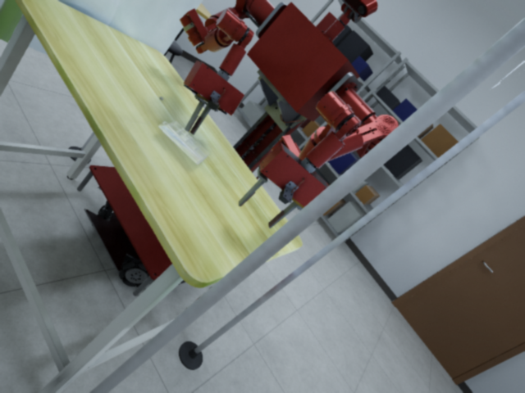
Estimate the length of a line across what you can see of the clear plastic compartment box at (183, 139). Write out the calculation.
Actual size ~ 16.6 cm
Endpoints: (164, 121), (204, 159)
Apparent size = sqrt((204 - 164)**2 + (159 - 121)**2) = 55 px
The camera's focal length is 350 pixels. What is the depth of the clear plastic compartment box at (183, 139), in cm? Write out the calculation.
Distance from the camera = focal length * actual size / apparent size = 350 * 16.6 / 55 = 105.6 cm
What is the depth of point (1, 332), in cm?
104.1
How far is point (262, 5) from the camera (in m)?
1.266
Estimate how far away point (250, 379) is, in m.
1.626
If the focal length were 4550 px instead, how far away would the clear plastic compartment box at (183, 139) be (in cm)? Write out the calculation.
Distance from the camera = focal length * actual size / apparent size = 4550 * 16.6 / 55 = 1373.3 cm
